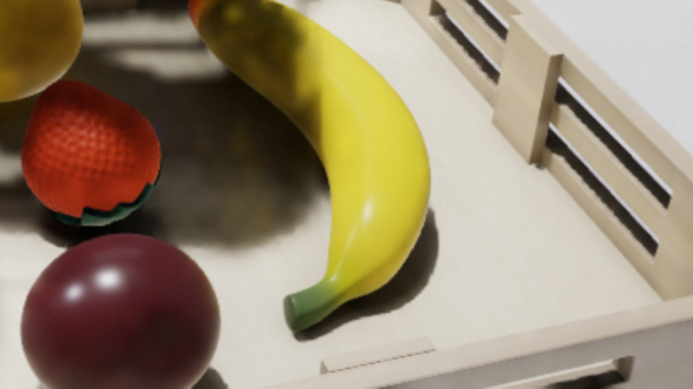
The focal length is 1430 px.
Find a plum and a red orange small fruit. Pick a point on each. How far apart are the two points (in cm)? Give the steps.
Plum: pixel (169, 340), depth ≈ 38.5 cm
Red orange small fruit: pixel (84, 126), depth ≈ 46.0 cm
Offset in the image plane ≈ 6.5 cm
Depth offset = 46.0 - 38.5 = 7.5 cm
Distance = √(offset in the image plane² + depth offset²) = √(6.5² + 7.5²) = 9.9 cm
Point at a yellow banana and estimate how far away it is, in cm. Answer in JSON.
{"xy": [391, 205], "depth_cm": 45.8}
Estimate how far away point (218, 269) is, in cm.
46.8
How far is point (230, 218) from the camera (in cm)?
49.2
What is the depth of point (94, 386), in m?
0.382
